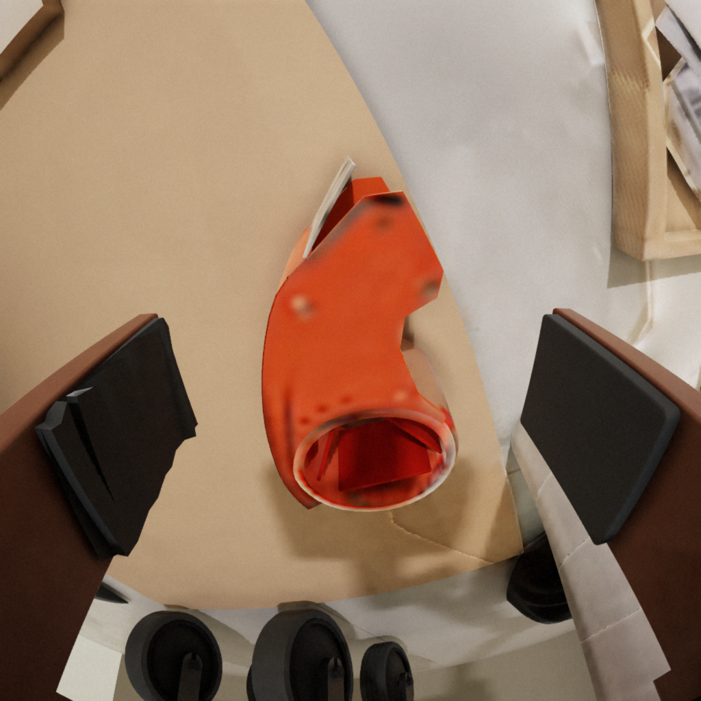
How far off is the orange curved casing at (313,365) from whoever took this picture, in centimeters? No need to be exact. Roughly 13 cm from the viewpoint.
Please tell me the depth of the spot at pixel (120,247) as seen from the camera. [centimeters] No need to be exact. The spot at pixel (120,247) sits about 15 cm away.
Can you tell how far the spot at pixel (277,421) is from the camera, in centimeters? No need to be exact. 14 cm.
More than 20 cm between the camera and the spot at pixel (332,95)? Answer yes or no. no
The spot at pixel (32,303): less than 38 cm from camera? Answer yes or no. yes
